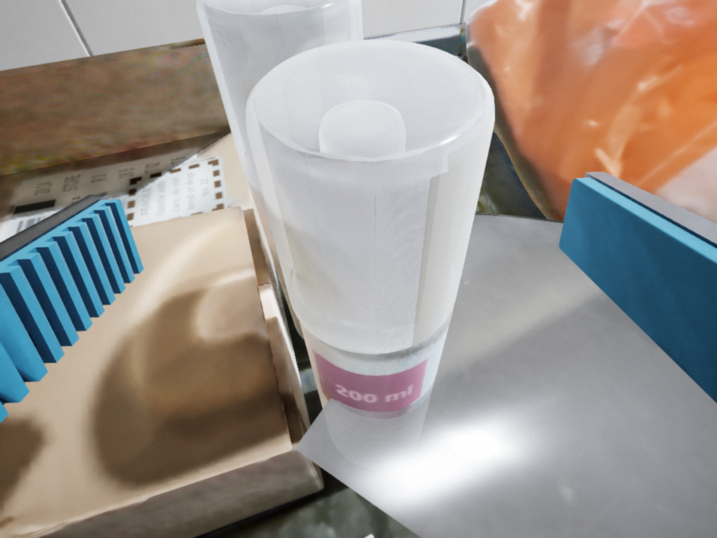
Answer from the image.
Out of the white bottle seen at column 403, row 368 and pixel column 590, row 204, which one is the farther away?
the white bottle seen at column 403, row 368
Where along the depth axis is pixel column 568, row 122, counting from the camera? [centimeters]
~28.7 centimeters
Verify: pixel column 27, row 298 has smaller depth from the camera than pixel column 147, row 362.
yes
